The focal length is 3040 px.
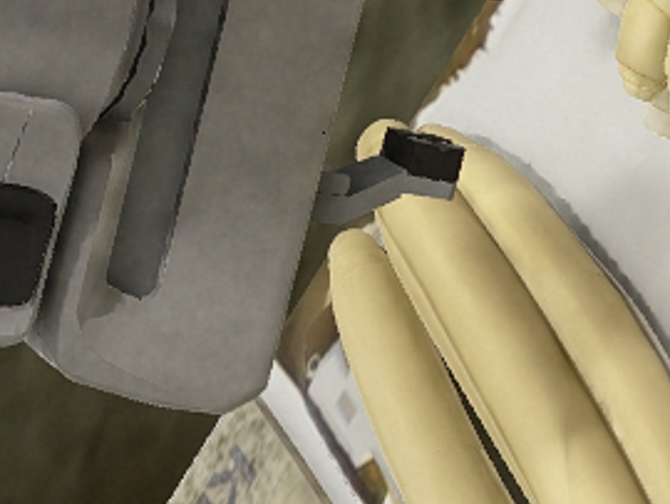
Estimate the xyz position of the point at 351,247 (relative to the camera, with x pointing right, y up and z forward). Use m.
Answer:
(0.006, 0.002, 1.108)

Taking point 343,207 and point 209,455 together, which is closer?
point 343,207

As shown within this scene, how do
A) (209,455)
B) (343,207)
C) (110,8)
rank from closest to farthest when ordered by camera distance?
1. (110,8)
2. (343,207)
3. (209,455)

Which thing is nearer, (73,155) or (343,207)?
(73,155)

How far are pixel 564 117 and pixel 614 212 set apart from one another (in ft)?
0.188

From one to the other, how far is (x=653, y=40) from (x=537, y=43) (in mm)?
188

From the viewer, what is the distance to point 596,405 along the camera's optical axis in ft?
3.088

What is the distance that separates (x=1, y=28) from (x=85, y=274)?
0.250 feet

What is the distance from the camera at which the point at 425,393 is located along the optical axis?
1.032m

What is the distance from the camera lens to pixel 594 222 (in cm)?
102.1

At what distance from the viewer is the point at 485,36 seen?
1121 millimetres

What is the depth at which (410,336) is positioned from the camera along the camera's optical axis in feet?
3.474

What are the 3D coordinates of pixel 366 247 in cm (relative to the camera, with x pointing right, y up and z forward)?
(1.1, 0.2, 110.7)

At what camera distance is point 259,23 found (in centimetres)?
77.2

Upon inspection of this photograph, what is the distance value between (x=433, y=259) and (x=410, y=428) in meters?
0.058

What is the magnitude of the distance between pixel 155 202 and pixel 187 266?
1.9cm

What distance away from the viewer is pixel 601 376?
94.8cm

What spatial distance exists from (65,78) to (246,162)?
0.071m

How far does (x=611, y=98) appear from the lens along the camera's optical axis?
3.407 ft

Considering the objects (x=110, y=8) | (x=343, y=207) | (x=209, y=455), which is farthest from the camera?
(x=209, y=455)

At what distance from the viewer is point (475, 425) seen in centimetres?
103.6

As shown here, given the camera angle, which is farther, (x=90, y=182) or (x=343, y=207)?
(x=343, y=207)

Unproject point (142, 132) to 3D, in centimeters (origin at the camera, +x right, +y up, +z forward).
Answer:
(-4.9, 3.0, 76.9)
